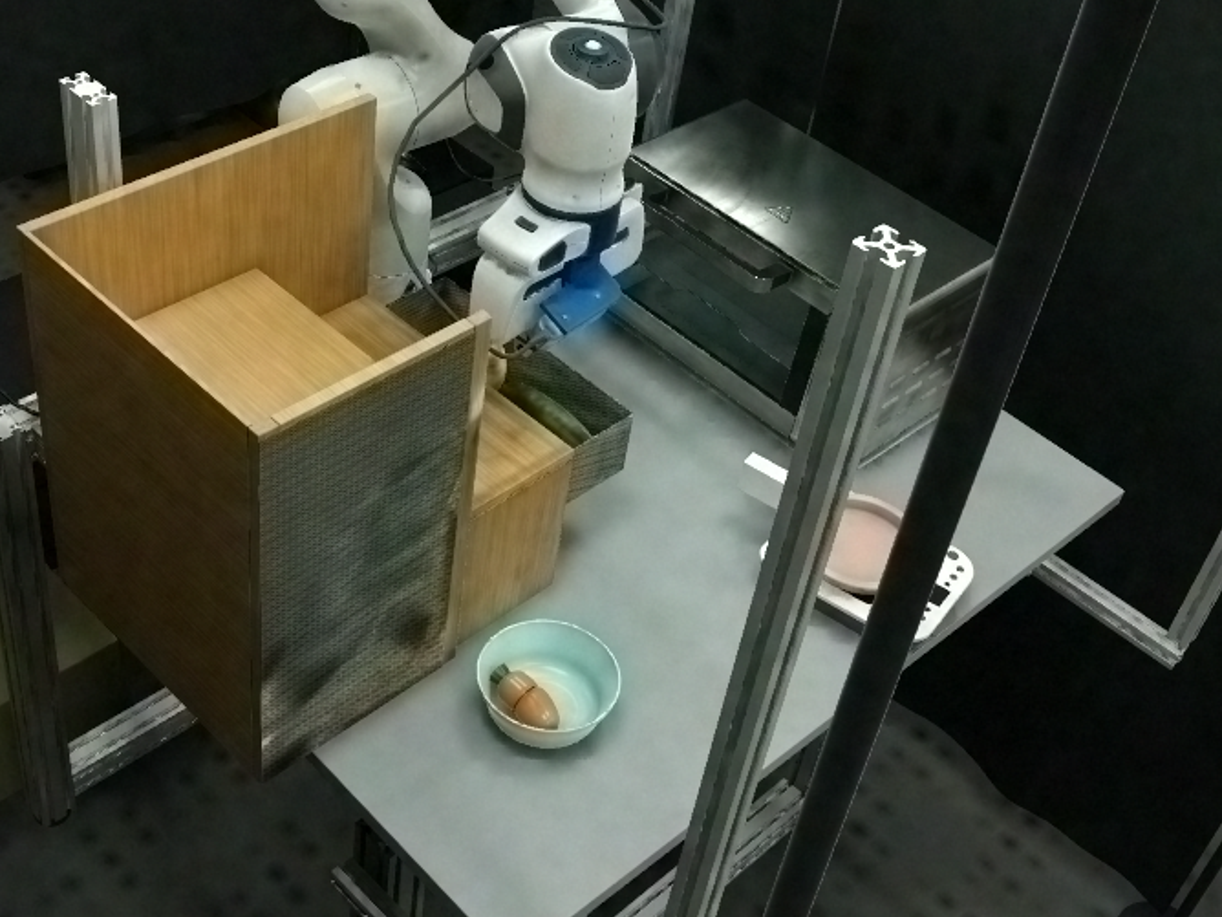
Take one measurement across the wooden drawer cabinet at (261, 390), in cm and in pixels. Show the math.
Actual size ≈ 50.3 cm
Edge pixels: (101, 194), (464, 640)
Apparent size = √((464 - 101)² + (640 - 194)²) = 575 px
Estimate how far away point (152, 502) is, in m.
1.33
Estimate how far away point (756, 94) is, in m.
2.33
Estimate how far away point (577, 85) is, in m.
1.33
